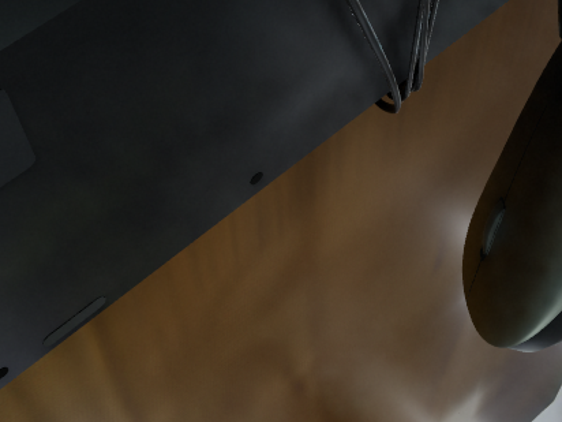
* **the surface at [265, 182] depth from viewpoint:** 27.1 centimeters
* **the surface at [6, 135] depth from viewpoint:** 16.5 centimeters
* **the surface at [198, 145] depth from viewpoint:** 22.3 centimeters
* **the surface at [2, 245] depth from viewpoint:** 19.0 centimeters
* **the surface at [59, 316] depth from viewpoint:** 23.4 centimeters
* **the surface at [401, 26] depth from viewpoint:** 26.3 centimeters
